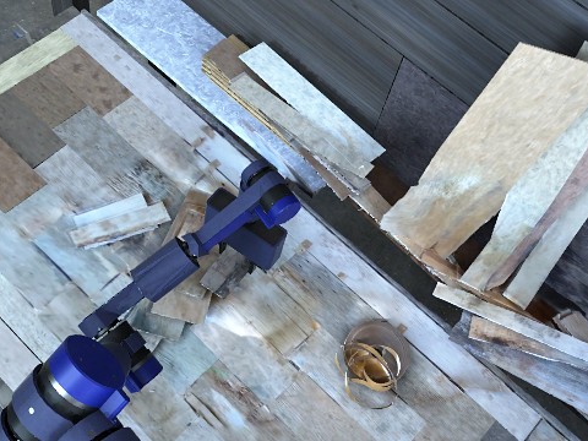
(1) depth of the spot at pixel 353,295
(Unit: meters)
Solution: roughly 1.58 m
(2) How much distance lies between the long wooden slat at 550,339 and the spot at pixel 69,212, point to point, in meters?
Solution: roughly 0.96 m
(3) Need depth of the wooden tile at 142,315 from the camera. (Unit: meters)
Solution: roughly 1.48 m
